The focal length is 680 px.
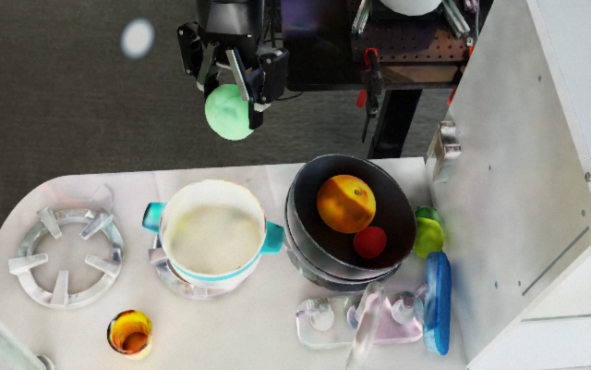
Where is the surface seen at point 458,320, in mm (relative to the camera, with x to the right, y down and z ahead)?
(202, 168, 847)

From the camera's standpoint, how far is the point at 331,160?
2.899 ft

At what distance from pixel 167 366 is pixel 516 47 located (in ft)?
1.72

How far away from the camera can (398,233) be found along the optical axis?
0.88 m

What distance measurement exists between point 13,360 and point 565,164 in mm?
565

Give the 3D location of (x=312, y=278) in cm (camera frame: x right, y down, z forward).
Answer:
(2.2, 11.9, 86.8)

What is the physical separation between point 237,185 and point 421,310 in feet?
0.89

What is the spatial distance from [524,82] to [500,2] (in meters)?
0.10

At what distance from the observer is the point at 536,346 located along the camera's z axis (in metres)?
0.80

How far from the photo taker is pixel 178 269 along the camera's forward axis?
2.604 ft

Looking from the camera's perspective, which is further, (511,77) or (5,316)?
(5,316)

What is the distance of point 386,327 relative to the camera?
826mm

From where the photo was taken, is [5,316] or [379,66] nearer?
[5,316]

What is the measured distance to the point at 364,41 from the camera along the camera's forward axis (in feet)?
4.85

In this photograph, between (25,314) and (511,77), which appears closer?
(511,77)

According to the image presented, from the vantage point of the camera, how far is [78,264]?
86.5cm

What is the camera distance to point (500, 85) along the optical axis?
675 mm
